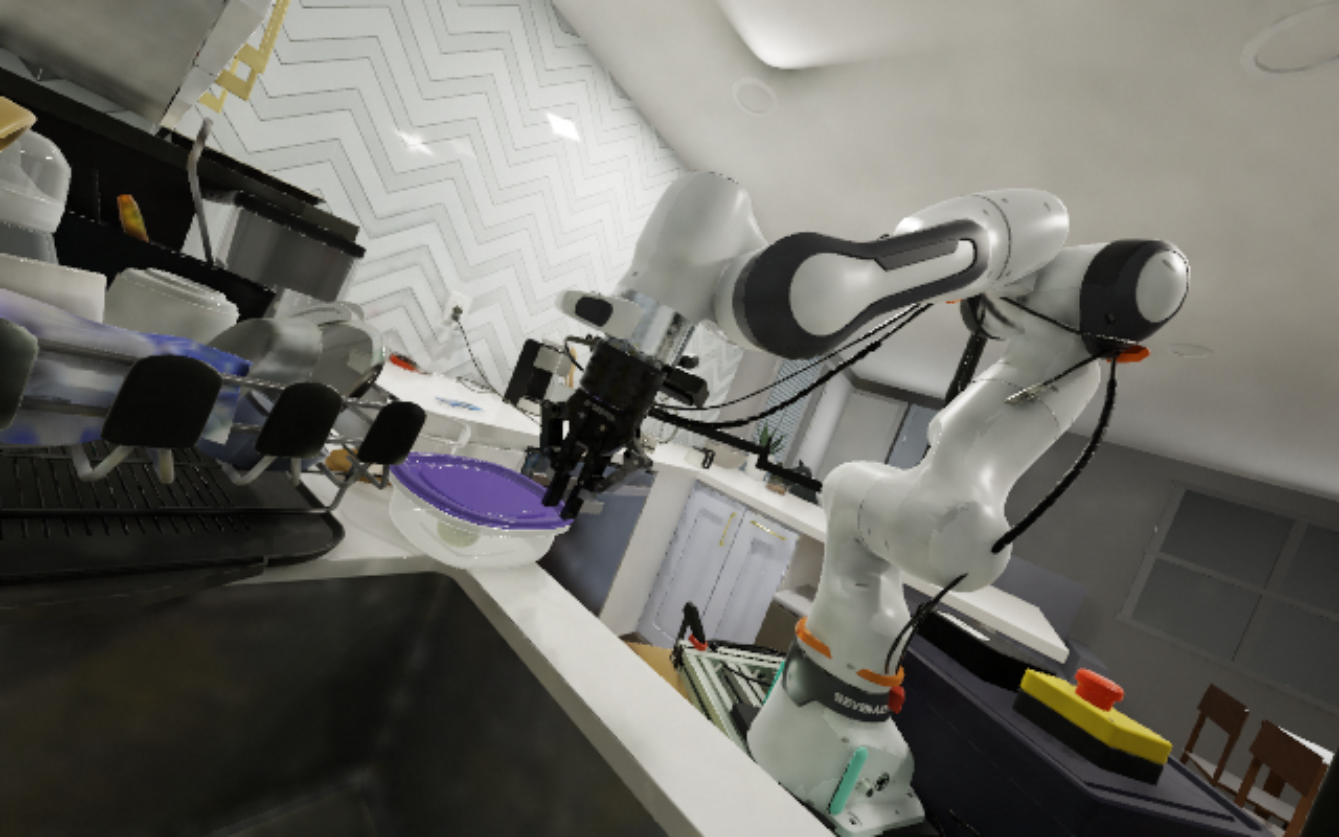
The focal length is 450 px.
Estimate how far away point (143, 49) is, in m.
0.52
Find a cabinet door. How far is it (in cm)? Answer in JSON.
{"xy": [701, 524], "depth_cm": 193.3}
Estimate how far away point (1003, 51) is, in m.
1.11
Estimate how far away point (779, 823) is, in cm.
27.3
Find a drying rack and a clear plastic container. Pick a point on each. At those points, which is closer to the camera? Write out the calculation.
Drying rack: pixel (70, 532), depth ~ 26.6 cm
Clear plastic container: pixel (515, 551), depth ~ 43.6 cm
Comparison: 26.6 < 43.6
Closer: drying rack
